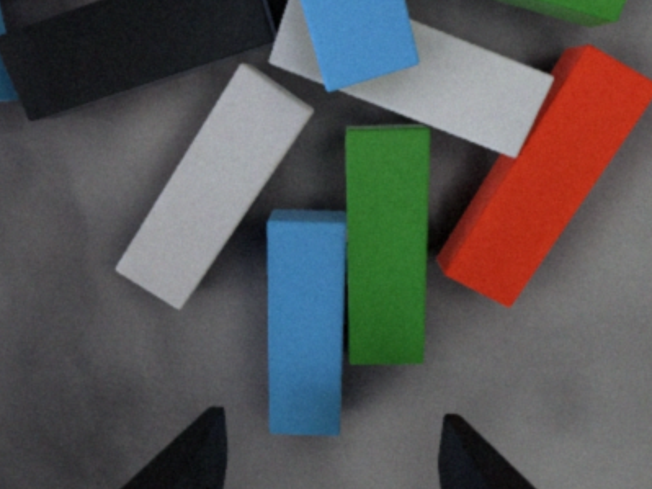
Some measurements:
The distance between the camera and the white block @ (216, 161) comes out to 0.10 m.
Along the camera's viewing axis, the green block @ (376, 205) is 0.10 m out.
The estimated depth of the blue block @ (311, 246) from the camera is 0.11 m.
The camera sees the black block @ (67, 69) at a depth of 0.10 m.
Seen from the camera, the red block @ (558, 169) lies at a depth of 0.10 m.
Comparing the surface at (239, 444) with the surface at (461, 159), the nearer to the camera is the surface at (461, 159).
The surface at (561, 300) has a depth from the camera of 0.12 m.
